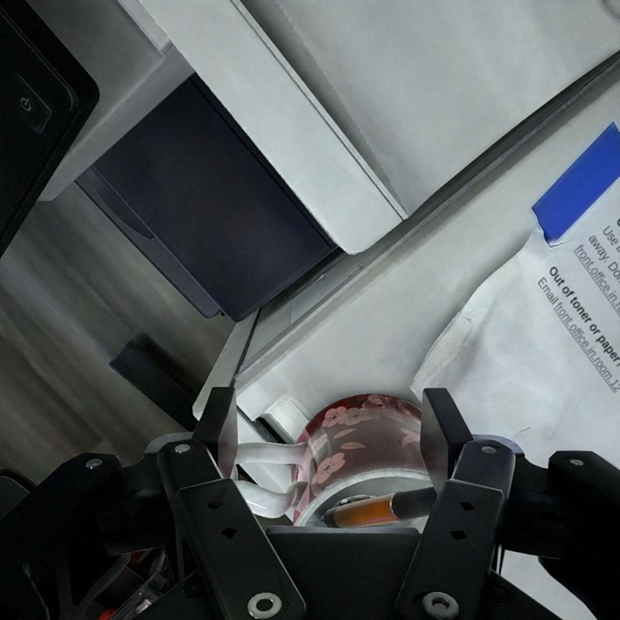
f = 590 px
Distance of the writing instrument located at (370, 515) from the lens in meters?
0.277 m
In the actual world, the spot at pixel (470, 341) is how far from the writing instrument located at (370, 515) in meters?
0.106 m
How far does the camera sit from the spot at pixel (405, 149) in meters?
0.269 m
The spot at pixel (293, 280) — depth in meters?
0.481 m
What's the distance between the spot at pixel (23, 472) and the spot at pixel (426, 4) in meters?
1.449 m
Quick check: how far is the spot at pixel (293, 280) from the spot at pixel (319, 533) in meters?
0.376 m
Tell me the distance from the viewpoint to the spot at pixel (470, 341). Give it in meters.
0.317 m
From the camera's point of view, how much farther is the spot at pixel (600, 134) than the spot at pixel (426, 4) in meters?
0.046 m
